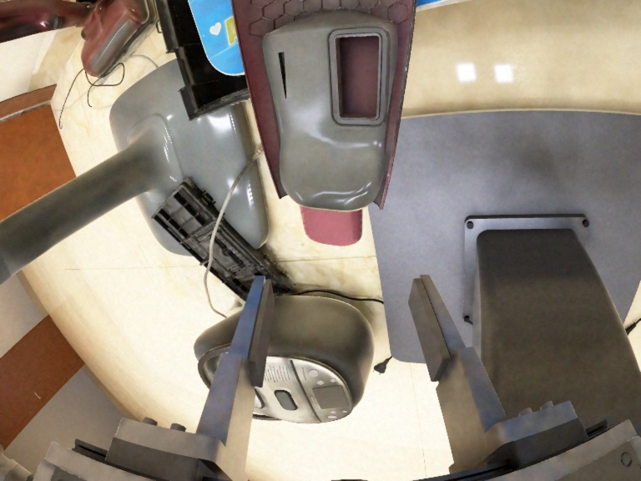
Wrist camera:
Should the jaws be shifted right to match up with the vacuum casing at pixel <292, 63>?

no

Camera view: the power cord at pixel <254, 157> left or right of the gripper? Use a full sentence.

Measured against the claw, the power cord at pixel <254, 157> lies left.

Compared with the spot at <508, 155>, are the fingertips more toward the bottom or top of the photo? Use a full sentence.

The fingertips are nearer the bottom of the photo than the spot at <508, 155>.

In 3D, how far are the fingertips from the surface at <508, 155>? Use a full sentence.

The surface at <508, 155> is located 34.4cm from the end effector's fingertips.

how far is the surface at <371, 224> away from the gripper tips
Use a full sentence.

Right now, the surface at <371, 224> is 35.7cm from the gripper tips.

